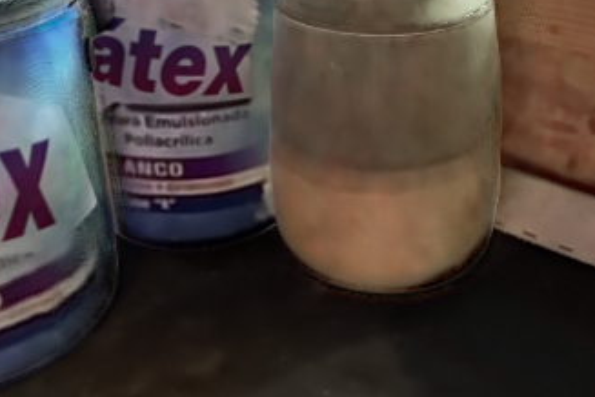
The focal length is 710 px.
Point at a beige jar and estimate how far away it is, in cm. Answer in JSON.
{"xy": [386, 184], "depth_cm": 36.9}
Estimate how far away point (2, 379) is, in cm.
36.1
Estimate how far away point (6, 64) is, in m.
0.303
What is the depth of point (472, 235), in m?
0.404
